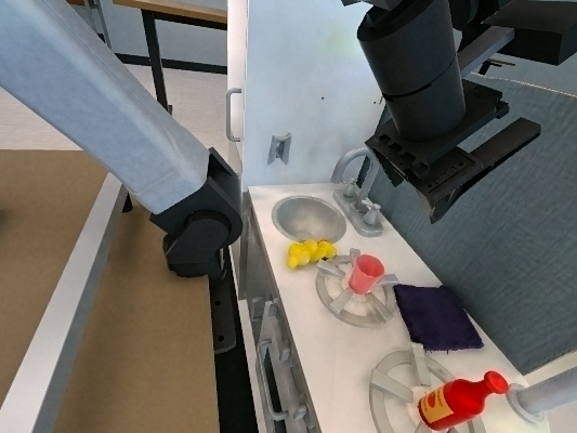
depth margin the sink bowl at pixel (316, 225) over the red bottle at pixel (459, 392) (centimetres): 35.8
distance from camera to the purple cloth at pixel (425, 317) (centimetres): 37.6
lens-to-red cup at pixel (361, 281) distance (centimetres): 35.9
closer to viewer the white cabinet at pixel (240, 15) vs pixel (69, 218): pixel (69, 218)
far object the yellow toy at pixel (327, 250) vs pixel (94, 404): yellow toy at pixel (327, 250)
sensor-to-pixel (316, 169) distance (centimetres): 61.1
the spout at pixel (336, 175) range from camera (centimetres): 46.6
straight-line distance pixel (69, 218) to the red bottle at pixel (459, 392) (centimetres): 46.6
